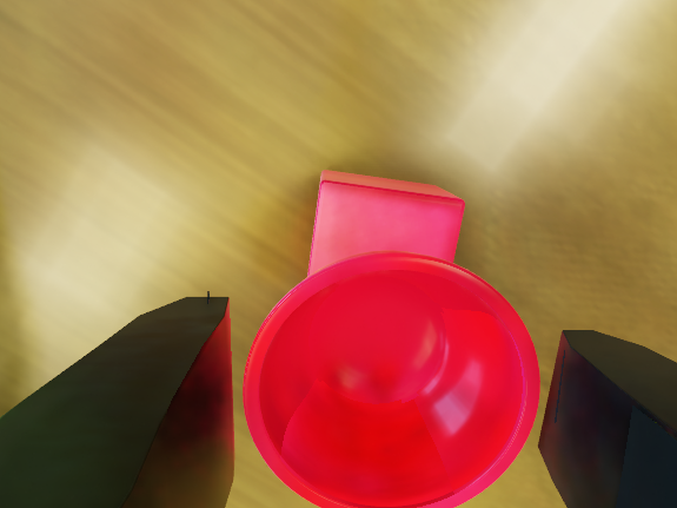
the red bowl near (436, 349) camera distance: 0.099 meters
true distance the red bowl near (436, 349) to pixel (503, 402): 0.018 meters
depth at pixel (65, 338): 0.131 meters
